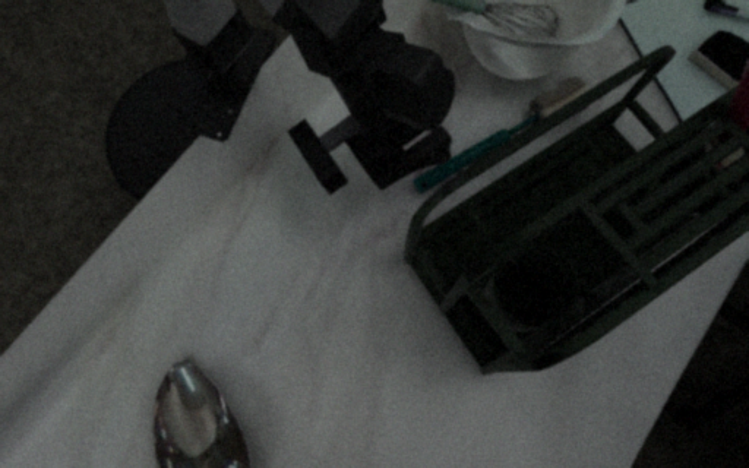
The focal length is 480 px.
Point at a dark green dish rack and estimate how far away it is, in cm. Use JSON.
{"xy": [597, 174], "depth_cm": 65.5}
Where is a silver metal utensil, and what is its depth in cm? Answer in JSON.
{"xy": [192, 407], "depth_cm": 59.5}
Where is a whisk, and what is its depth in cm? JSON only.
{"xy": [483, 6], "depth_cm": 60.0}
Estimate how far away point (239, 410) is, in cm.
59.3
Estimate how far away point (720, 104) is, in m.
0.41
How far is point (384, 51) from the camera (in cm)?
41.9
